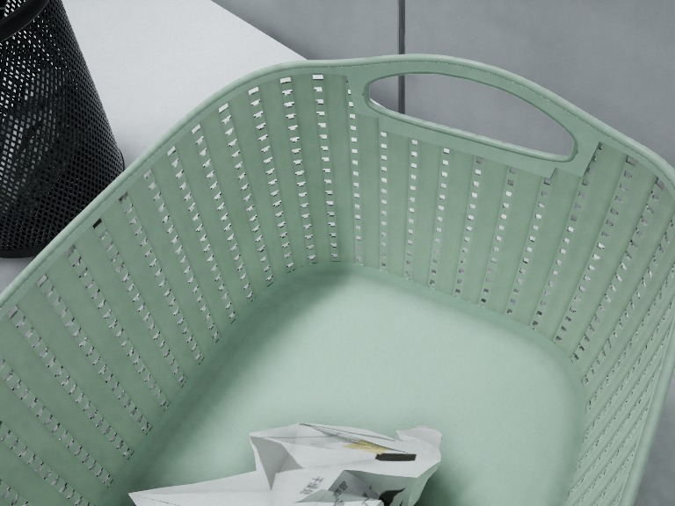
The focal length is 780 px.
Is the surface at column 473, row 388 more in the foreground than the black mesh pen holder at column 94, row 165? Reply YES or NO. YES
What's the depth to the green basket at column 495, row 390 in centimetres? 27.1 centimetres
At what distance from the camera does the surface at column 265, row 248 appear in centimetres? 29.2 centimetres
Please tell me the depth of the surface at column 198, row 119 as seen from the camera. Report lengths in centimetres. 24.0 centimetres
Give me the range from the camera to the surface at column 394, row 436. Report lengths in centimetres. 26.3 centimetres
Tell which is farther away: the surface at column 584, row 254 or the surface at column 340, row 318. the surface at column 340, row 318
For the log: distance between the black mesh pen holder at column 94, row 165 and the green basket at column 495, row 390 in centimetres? 18.5 centimetres
